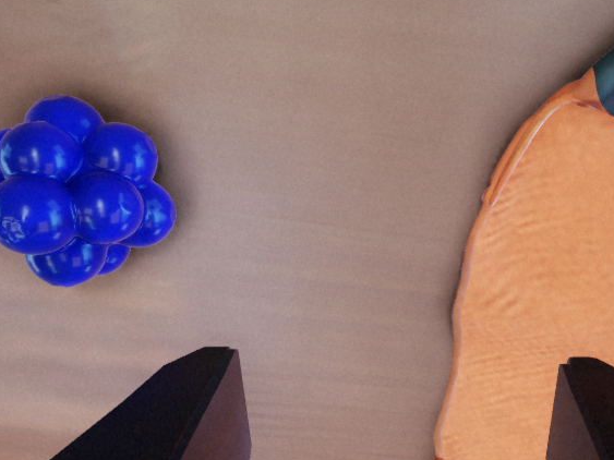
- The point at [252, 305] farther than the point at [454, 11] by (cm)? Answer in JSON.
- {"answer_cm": 3.7}
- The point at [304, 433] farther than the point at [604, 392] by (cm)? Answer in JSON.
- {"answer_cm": 11.0}
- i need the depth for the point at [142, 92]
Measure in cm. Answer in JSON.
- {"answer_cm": 15.2}
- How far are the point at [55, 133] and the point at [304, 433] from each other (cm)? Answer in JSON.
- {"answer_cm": 11.5}
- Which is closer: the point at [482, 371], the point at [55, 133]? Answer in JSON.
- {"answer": "point at [55, 133]"}
